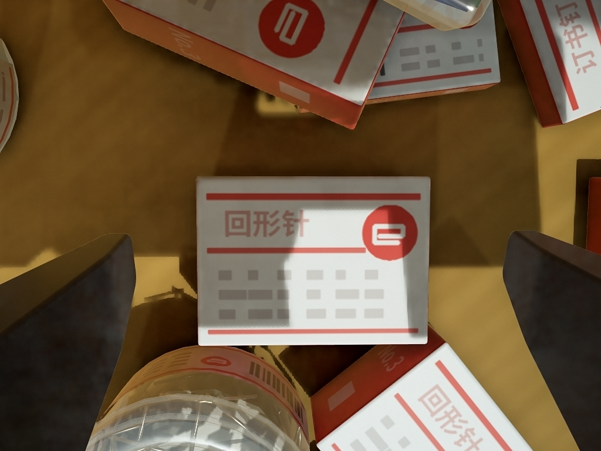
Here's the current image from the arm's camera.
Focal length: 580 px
Between pixel 53,315 and pixel 242,117, the one more in the foreground is pixel 53,315.
From where the picture was taken, pixel 114,340 is about 96 millimetres away.
The estimated distance from pixel 534,133 to pixel 53,315 is 131 millimetres.
Relative to the camera, pixel 26,136 sits at a depth of 154 millimetres.
